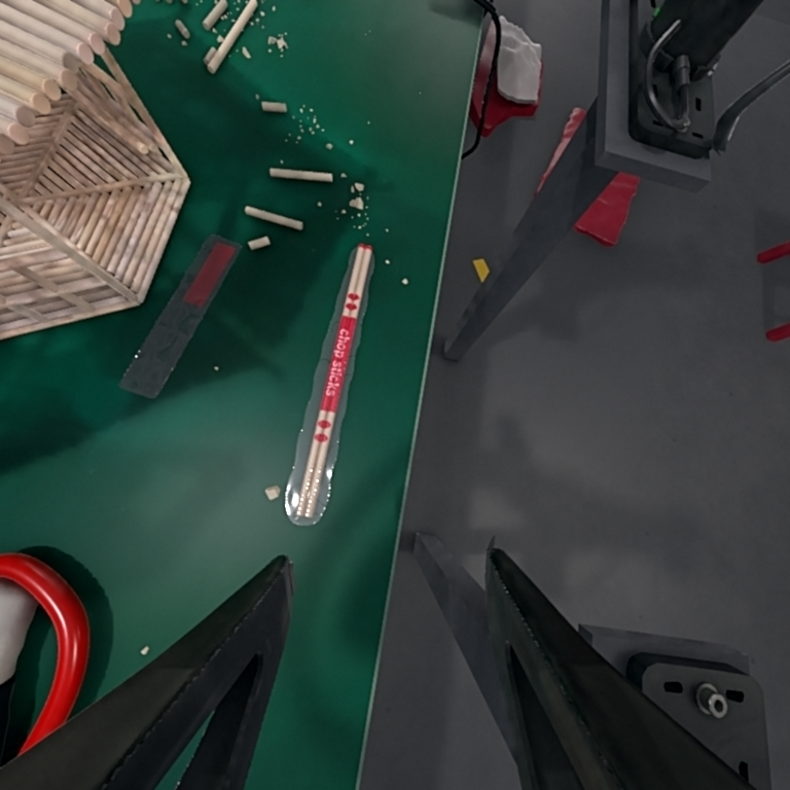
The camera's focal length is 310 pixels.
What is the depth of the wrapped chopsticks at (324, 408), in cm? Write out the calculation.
True size ≈ 17.6 cm
Endpoints: (301, 525), (356, 247)
Apparent size = √((356 − 301)² + (525 − 247)²) = 283 px
Distance = focal length × true size / apparent size = 310 × 17.6 / 283 = 19.3 cm
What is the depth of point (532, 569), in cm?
87.9
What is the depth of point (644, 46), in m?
0.26
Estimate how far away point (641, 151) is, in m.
0.26
